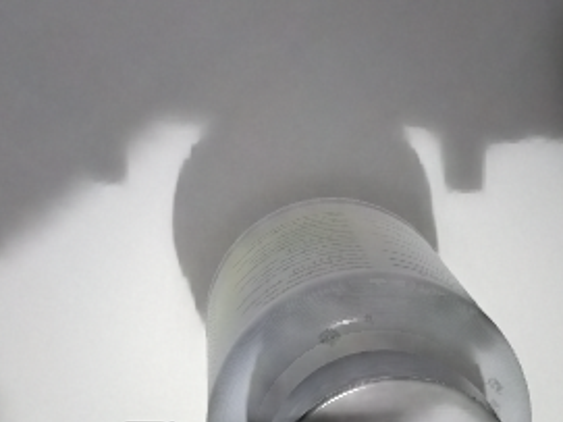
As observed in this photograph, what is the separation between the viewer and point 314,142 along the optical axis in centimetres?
26.0

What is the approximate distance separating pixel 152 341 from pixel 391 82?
80mm

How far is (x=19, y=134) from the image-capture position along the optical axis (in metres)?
0.255

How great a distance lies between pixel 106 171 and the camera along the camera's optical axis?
0.258 m

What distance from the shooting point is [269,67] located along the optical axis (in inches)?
10.08

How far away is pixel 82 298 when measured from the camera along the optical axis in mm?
264

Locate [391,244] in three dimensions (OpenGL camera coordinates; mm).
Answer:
(20, -6, -219)

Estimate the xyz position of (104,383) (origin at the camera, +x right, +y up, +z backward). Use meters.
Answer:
(-0.041, -0.040, -0.268)

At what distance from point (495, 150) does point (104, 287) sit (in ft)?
0.305

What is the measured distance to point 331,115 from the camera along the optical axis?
25.9cm

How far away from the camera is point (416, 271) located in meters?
0.202

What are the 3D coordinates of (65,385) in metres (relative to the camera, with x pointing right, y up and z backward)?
(-0.051, -0.041, -0.268)

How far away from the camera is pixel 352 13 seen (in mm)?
255

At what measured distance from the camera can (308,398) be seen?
173 mm
